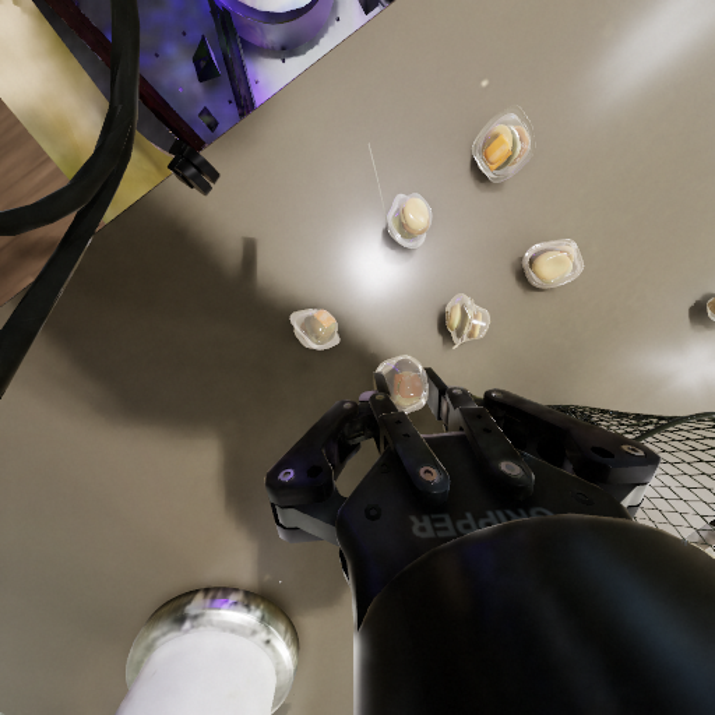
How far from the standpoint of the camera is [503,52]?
0.184 m

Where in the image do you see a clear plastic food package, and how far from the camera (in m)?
(496,138), 0.168 m

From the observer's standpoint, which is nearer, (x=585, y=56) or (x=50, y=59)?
(x=585, y=56)

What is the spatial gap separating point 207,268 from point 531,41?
1.096 feet

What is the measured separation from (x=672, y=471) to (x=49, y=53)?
879 millimetres

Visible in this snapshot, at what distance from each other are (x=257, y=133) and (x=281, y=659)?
1.682ft

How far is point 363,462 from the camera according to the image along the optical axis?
23.4cm

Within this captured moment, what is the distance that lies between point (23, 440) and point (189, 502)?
160 mm

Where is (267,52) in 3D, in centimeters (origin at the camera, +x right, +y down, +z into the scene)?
(-10.7, -36.1, 26.1)

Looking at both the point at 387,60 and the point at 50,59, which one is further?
the point at 50,59

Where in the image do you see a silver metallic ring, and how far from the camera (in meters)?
(219, 609), 0.229 meters

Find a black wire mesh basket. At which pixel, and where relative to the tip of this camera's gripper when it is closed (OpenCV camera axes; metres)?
(672, 423), offset (0.149, 0.020, -0.041)

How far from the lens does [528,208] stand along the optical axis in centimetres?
20.5

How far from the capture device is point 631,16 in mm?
186

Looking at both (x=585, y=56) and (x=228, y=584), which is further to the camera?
(x=228, y=584)

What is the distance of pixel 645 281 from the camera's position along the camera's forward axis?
0.223 meters

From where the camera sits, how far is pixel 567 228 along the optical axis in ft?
0.687

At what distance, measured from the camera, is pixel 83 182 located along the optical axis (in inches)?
2.43

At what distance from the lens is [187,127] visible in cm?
25.0

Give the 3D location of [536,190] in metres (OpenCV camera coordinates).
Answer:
(0.165, -0.153, 0.203)
